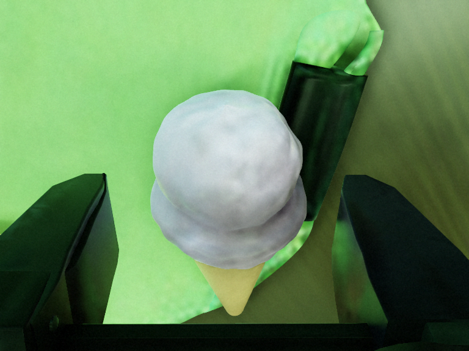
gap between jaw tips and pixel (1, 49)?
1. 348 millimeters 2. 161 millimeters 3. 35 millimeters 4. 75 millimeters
4. 75 millimeters
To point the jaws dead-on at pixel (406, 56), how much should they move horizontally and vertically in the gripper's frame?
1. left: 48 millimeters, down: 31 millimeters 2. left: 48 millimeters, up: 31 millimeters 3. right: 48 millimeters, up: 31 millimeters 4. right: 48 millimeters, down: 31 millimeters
3. right: 48 millimeters, up: 31 millimeters
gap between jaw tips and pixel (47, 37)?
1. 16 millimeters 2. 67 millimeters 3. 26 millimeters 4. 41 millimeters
2. 67 millimeters
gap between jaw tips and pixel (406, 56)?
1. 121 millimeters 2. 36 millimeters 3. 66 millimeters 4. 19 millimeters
3. 66 millimeters
